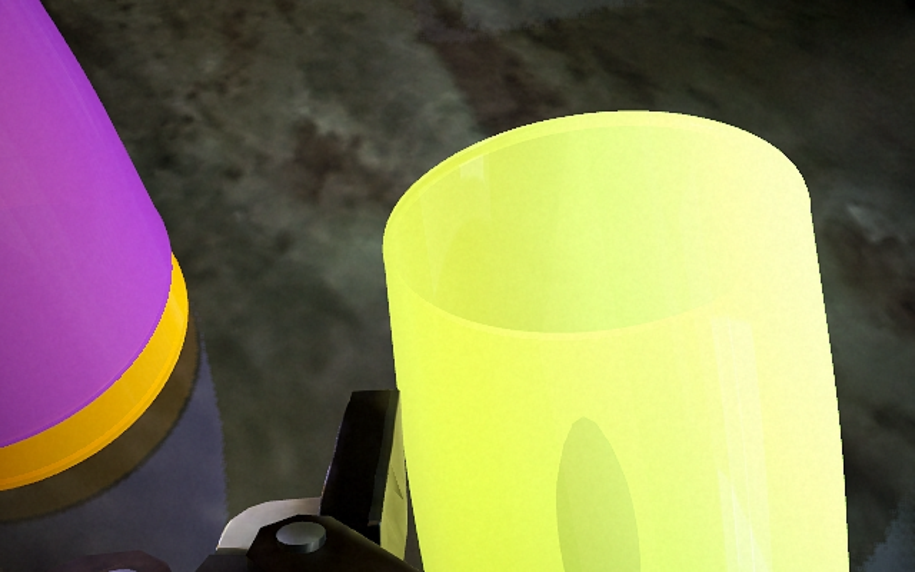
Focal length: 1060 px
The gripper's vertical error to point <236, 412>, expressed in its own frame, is 21 mm down.
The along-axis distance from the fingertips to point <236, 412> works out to 40 mm.
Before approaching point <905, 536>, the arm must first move 49 mm to the right and 35 mm down.
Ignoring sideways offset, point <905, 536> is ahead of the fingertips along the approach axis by 16 mm.
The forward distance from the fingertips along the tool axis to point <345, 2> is 146 mm.
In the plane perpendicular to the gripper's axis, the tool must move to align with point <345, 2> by 64 mm to the left and 51 mm up.
